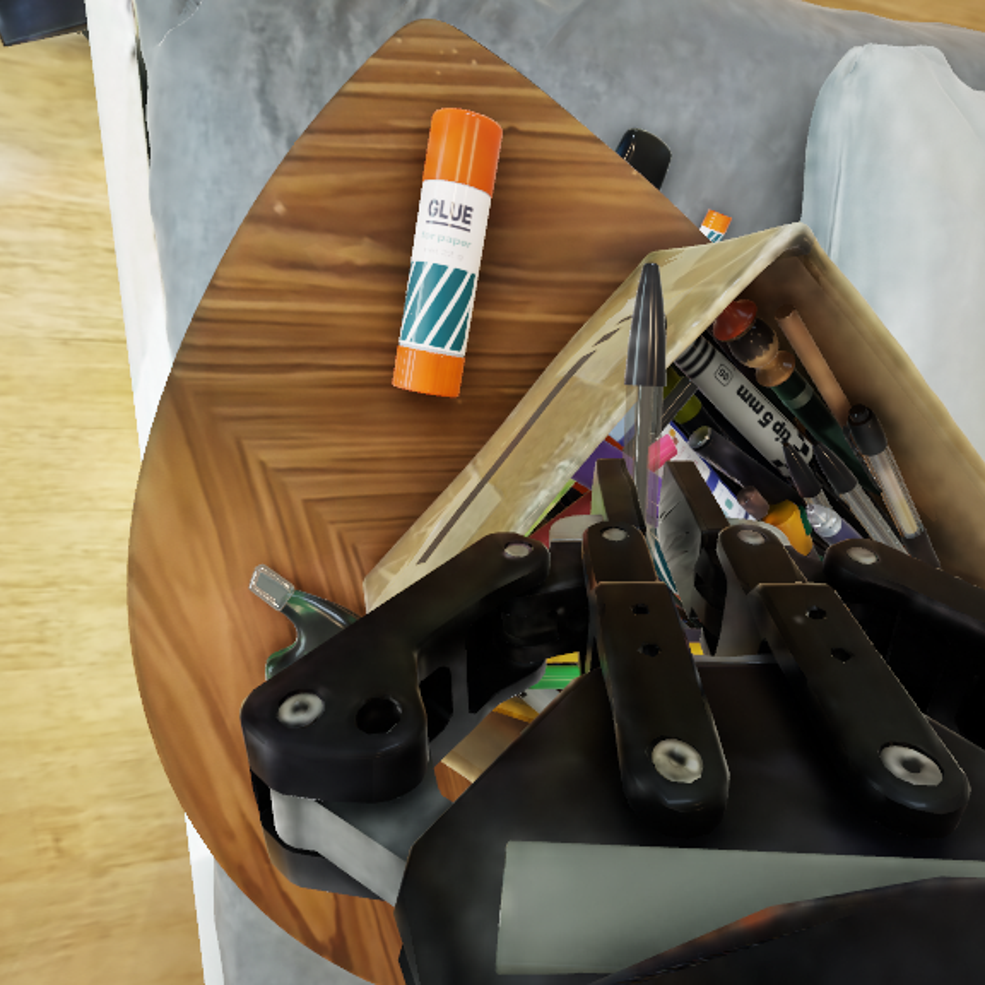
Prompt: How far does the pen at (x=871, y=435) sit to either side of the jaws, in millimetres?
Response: right by 107 mm

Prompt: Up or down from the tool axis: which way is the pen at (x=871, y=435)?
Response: down

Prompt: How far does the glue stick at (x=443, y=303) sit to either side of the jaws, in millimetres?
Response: left by 60 mm

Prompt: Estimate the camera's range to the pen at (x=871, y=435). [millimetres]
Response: 269 mm

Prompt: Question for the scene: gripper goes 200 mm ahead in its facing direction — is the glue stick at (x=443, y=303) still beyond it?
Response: no

